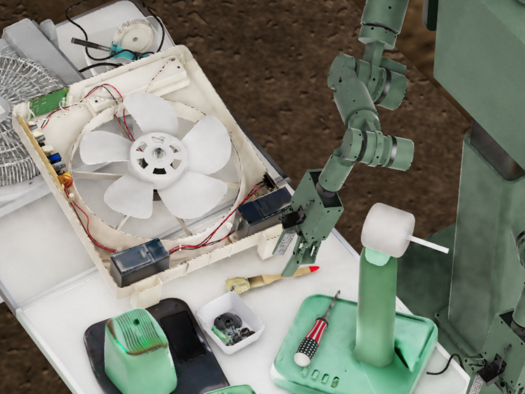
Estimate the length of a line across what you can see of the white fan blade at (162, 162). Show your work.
Actual size ≈ 28.5 cm
Endpoints: (85, 135), (227, 186)
Size in pixels = sqrt((227 - 85)^2 + (186 - 135)^2) = 151 px
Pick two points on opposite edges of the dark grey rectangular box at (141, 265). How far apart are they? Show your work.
Actual size ≈ 6.2 cm
Endpoints: (133, 246), (146, 277)
Size in pixels = sqrt((146 - 133)^2 + (277 - 246)^2) = 34 px
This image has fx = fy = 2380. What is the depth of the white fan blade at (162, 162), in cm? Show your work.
Depth = focal length * actual size / size in pixels = 2380 * 28.5 / 151 = 449.2 cm
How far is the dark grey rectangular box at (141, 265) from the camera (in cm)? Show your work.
Depth = focal length * actual size / size in pixels = 2380 * 6.2 / 34 = 434.0 cm
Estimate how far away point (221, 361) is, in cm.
428.2
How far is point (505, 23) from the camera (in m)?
4.043
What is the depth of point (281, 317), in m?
4.348
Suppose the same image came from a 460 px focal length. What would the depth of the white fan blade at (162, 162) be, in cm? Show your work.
Depth = focal length * actual size / size in pixels = 460 * 28.5 / 151 = 86.8 cm
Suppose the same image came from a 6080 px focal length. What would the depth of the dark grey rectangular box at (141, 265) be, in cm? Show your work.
Depth = focal length * actual size / size in pixels = 6080 * 6.2 / 34 = 1108.7 cm
